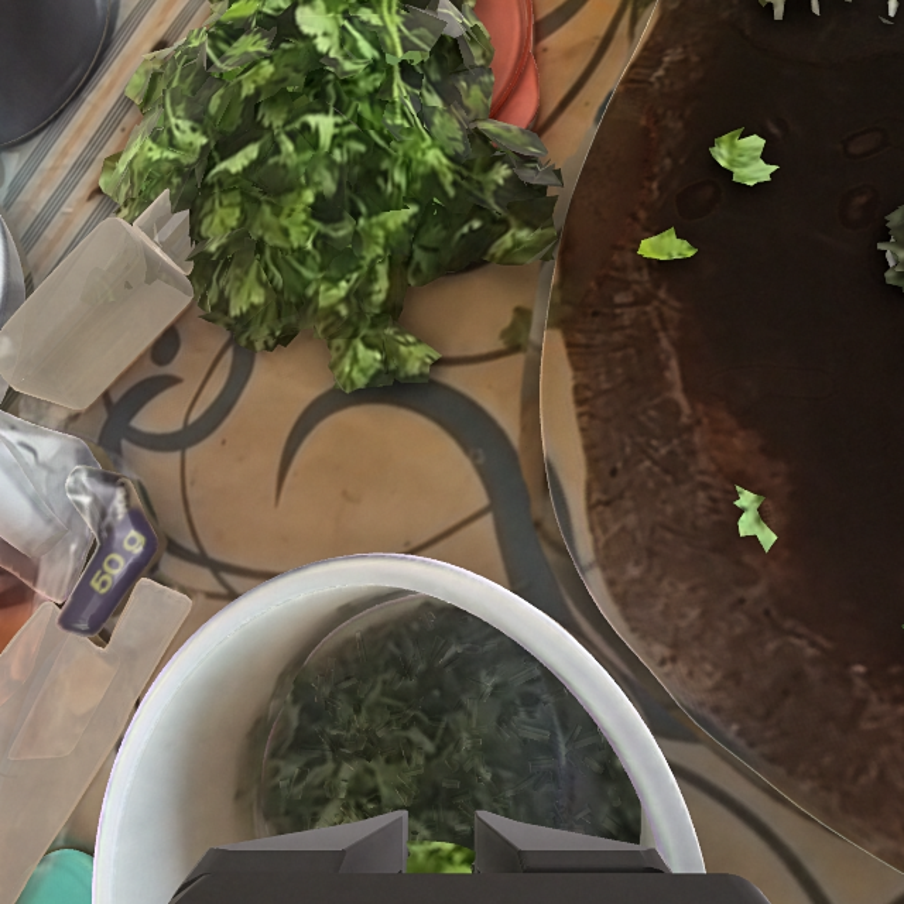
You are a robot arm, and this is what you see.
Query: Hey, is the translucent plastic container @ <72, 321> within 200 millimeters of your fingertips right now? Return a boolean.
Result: False
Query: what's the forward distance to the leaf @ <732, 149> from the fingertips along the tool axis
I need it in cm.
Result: 5.0 centimeters more.
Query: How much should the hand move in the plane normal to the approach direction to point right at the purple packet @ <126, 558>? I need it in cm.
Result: Shift 13.1 centimeters to the left and 5.8 centimeters up.
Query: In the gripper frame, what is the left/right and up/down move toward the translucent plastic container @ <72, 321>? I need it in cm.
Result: The sideways and vertical offset from the gripper's axis to the translucent plastic container @ <72, 321> is 16.7 centimeters to the left and 16.2 centimeters up.
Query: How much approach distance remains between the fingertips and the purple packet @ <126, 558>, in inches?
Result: I'd say 3.9 inches.
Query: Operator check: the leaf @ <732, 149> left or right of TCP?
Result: From what I can see, right.
